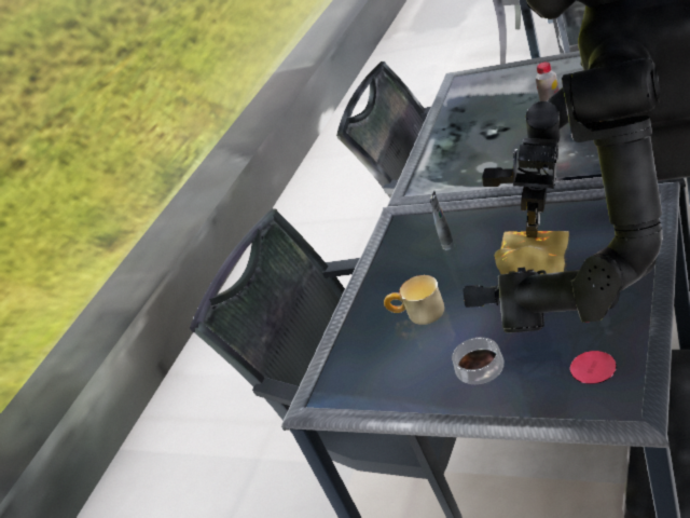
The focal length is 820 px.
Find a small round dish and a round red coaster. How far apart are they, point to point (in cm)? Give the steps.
Small round dish: pixel (472, 359), depth ≈ 180.7 cm
Round red coaster: pixel (604, 366), depth ≈ 169.1 cm
Offset across the image ≈ 25.3 cm
Depth offset = 180.7 − 169.1 = 11.6 cm
Distance = √(offset across the image² + depth offset²) = √(25.3² + 11.6²) = 27.8 cm
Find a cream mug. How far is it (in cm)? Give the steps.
Location: (423, 308)
Edges: (405, 282), (426, 324)
Apparent size = √((426 − 405)² + (324 − 282)²) = 47 px
Real size ≈ 11.3 cm
Depth = focal length × real size ÷ apparent size = 820 × 11.3 ÷ 47 = 197.1 cm
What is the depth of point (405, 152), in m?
2.907
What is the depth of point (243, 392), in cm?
310.6
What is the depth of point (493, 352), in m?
1.808
